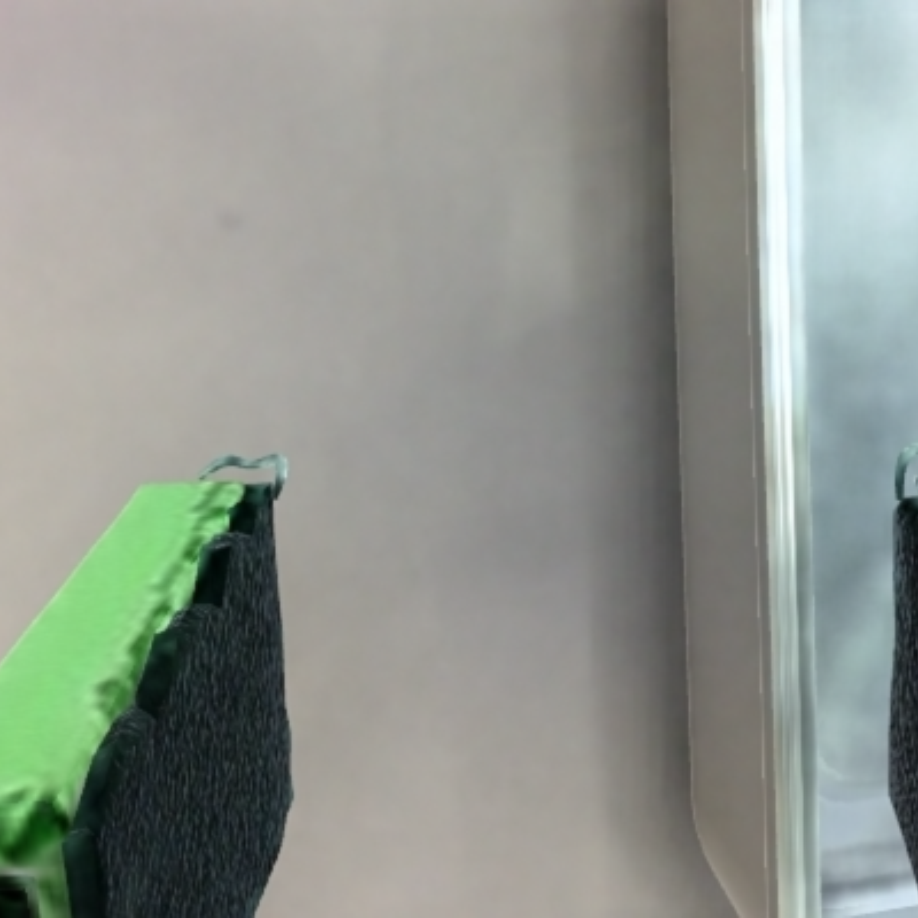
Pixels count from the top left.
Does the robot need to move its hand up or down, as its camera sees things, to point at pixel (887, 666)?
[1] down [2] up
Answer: 1
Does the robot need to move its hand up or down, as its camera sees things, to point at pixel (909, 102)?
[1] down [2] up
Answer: 2
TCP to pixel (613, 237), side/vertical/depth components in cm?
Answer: 0.4 centimetres to the right, 0.2 centimetres up, 9.9 centimetres forward
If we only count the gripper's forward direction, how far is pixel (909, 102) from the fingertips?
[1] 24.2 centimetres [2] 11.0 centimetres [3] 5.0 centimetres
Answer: 2
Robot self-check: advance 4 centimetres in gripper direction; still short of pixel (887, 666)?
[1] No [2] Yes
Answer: 2
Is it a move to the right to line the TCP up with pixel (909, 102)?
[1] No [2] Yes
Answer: 2
